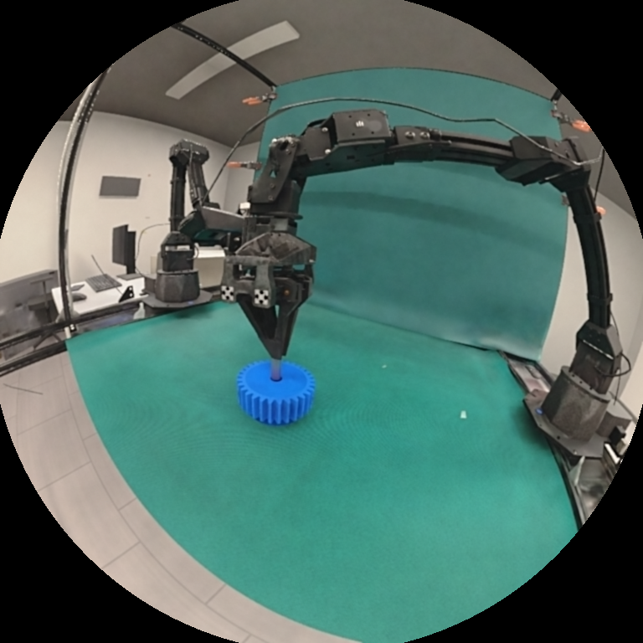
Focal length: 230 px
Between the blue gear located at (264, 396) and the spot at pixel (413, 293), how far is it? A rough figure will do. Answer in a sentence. The 3D distance between the spot at pixel (413, 293) and the blue gear located at (264, 396) comes to 23 inches.
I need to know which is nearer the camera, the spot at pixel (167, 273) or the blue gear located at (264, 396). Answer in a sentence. Checking the spot at pixel (167, 273) against the blue gear located at (264, 396), the one with less depth is the blue gear located at (264, 396).
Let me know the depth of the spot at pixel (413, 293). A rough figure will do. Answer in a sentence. Seen from the camera, the spot at pixel (413, 293) lies at a depth of 26 inches.
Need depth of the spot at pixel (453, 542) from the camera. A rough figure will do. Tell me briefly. The spot at pixel (453, 542) sits 4 inches from the camera.
